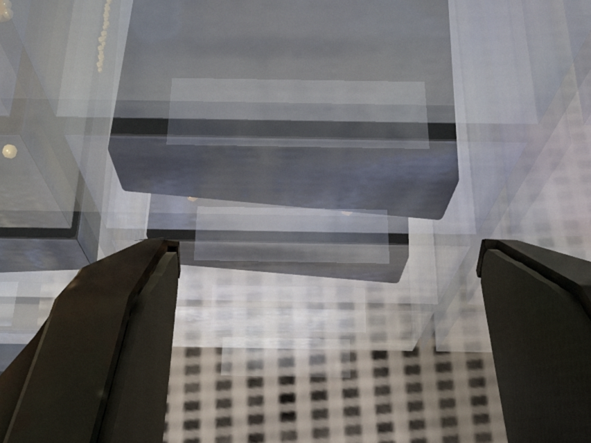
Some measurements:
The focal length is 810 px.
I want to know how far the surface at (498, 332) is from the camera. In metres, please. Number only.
0.101

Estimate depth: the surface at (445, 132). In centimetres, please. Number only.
11.0

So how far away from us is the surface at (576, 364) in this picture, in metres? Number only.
0.077

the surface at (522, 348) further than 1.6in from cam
yes

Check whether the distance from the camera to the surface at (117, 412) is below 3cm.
no

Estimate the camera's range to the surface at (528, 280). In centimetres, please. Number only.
9.0

